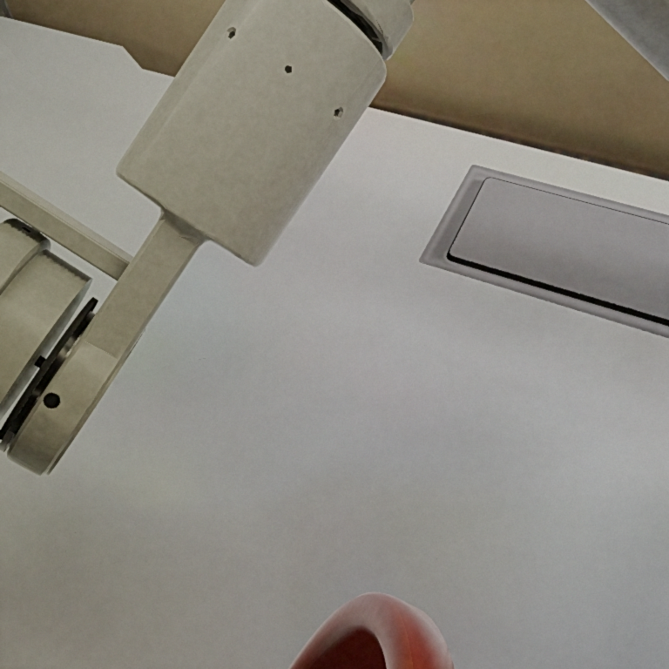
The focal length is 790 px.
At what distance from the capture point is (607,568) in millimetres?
545

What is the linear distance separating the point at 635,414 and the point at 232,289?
361 mm

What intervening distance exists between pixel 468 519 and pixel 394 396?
0.12 m

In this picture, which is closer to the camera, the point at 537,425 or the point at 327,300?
the point at 537,425

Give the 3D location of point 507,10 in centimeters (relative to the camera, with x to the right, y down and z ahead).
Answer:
(16.3, -30.6, 74.3)

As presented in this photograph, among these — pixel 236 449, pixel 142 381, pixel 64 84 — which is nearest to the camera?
pixel 236 449

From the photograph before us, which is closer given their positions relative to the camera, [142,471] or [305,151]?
[305,151]

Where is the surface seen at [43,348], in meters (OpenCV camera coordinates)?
(-0.156, 0.008, 0.424)

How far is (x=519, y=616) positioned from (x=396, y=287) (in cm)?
30.0

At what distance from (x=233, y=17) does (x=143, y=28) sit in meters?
0.66

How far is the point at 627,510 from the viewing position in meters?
0.57

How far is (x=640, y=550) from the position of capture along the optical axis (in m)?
0.55

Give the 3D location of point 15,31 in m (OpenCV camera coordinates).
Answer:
(-0.408, -0.387, 1.005)

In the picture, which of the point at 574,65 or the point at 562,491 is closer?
the point at 562,491

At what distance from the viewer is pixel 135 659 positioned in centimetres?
53.1

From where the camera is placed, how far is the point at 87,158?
33.33 inches

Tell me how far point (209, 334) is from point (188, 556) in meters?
0.20

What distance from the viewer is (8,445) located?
1.359 ft

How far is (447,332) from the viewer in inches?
26.57

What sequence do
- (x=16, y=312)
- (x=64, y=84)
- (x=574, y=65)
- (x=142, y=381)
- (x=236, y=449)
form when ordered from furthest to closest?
(x=64, y=84), (x=574, y=65), (x=142, y=381), (x=236, y=449), (x=16, y=312)

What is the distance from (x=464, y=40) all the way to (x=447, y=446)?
1.388 feet

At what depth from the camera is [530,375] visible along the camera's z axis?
64.3 cm

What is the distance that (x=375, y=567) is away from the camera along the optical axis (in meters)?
0.56
